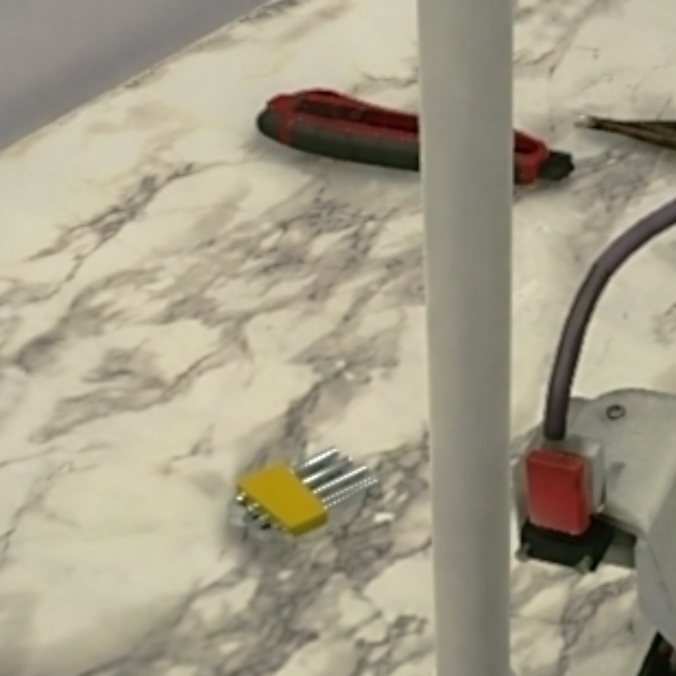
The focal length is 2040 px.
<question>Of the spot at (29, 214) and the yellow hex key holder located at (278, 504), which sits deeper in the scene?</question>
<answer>the spot at (29, 214)</answer>
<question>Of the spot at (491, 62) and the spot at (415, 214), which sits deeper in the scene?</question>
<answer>the spot at (415, 214)</answer>
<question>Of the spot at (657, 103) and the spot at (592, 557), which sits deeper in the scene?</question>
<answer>the spot at (657, 103)</answer>
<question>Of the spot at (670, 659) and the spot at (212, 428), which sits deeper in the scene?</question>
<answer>the spot at (212, 428)</answer>
